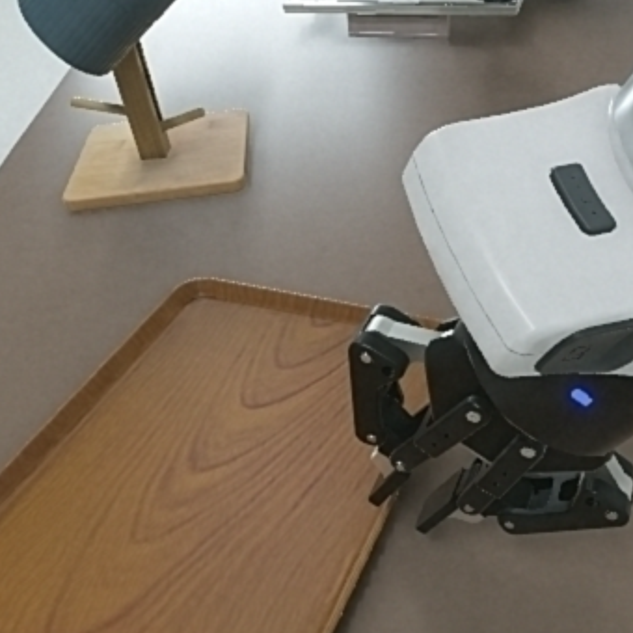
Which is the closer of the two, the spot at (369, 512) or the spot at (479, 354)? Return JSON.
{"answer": "spot at (479, 354)"}
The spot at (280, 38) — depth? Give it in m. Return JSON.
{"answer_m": 0.984}
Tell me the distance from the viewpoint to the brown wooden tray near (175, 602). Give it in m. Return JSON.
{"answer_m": 0.346}
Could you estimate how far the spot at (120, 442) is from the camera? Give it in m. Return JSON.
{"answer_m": 0.438}
